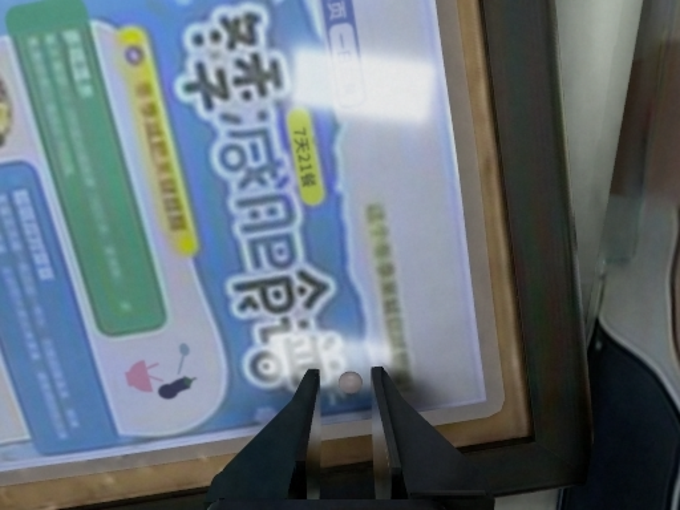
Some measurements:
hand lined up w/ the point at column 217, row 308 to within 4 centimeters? no
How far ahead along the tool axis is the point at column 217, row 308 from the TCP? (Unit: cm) ~0.8 centimeters
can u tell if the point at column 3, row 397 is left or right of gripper left
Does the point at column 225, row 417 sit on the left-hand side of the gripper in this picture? yes
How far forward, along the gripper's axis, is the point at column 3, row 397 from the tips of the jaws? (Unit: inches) ~0.3 inches
